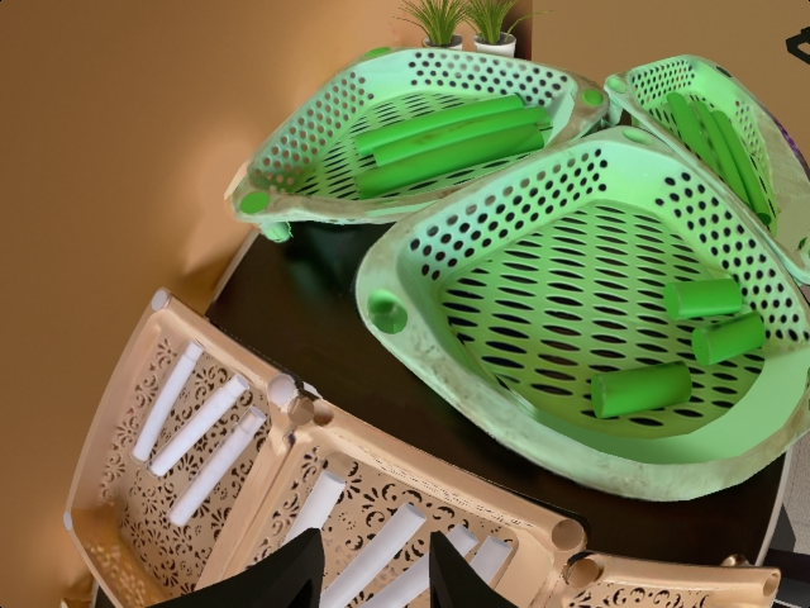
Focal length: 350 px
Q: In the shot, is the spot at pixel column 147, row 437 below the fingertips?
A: no
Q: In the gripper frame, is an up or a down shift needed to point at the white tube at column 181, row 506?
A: down
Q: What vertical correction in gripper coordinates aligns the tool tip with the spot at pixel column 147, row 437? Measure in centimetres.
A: down 7.3 centimetres
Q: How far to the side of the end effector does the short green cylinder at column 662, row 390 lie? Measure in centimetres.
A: right 18.3 centimetres
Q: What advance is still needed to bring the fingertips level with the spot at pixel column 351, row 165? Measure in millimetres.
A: around 292 millimetres
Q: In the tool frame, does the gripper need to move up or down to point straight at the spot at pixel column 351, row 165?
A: up
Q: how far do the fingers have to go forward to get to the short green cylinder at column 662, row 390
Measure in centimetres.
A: around 10.7 centimetres
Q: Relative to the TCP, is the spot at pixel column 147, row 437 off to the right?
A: no
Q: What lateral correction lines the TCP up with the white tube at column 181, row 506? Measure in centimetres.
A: left 17.8 centimetres
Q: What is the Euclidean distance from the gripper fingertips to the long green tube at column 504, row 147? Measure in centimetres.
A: around 32.8 centimetres
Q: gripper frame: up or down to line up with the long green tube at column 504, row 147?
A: up
